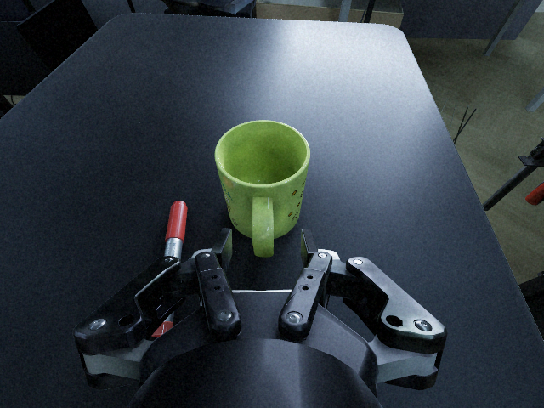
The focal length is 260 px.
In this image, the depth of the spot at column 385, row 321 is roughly 10.0cm.
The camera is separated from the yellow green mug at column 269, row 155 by 29.0cm.
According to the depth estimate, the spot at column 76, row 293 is 25.5cm from the camera.
